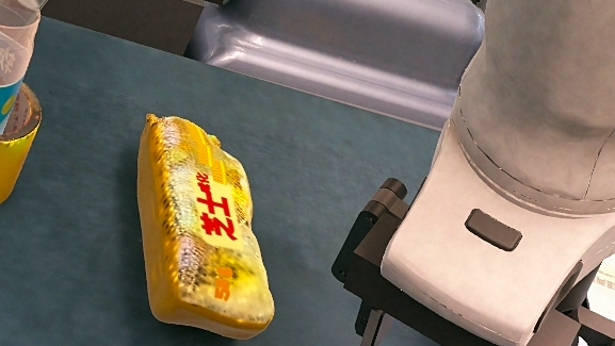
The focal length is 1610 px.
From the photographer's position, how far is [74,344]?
2.827ft

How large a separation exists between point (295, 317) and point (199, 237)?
0.324 ft

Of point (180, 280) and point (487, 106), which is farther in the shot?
point (180, 280)

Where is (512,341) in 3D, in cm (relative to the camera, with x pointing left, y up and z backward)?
(-7.7, -6.3, -60.3)

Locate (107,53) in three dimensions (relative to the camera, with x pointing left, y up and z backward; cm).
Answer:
(13.9, 8.3, -111.9)

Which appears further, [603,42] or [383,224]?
[383,224]

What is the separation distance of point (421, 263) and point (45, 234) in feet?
1.226

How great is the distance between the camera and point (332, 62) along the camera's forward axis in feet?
4.395

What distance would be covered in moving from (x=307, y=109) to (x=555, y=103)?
1.985ft

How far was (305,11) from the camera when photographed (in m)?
1.312

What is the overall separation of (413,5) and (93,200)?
45.0cm

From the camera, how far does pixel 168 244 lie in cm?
89.1

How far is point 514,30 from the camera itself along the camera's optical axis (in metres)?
0.570

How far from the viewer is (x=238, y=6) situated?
1316mm

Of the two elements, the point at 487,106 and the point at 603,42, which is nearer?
the point at 603,42

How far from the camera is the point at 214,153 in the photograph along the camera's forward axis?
3.184 ft

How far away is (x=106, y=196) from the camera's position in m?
0.982
